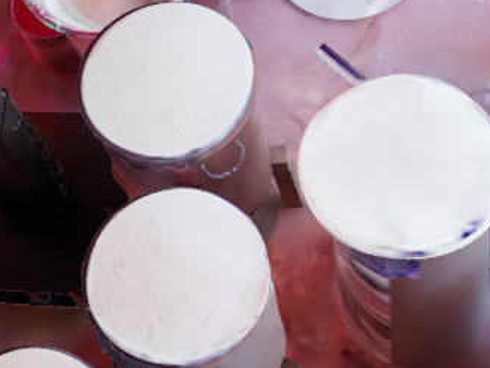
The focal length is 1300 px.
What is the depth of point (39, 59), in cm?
391.4
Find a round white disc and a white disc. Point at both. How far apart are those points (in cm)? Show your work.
Round white disc: pixel (211, 287), depth ≈ 268.5 cm
White disc: pixel (178, 94), depth ≈ 287.9 cm
Difference in the image plane ≈ 41.8 cm
Depth difference = 287.9 − 268.5 = 19.4 cm
Straight-line distance = √(difference in the image plane² + depth difference²) = √(41.8² + 19.4²) = 46.1 cm
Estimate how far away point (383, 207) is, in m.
2.619
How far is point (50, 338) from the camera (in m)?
3.606
